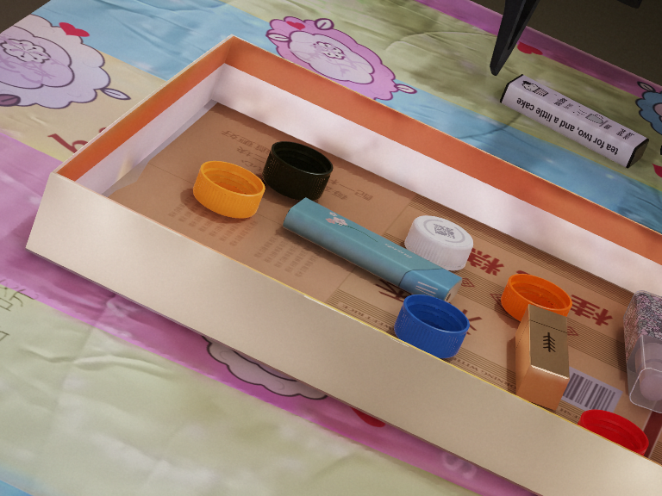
the gold lipstick at x=543, y=334 range from camera	113 centimetres
camera range to the yellow-orange bottle cap at x=228, y=191	115 centimetres
lens-to-teal rectangular case at x=393, y=268 distance	115 centimetres
Euclidean distance the yellow-orange bottle cap at x=228, y=191 to the teal rectangular case at x=393, y=268	8 centimetres
the black bottle cap at x=282, y=171 z distance from camera	120 centimetres
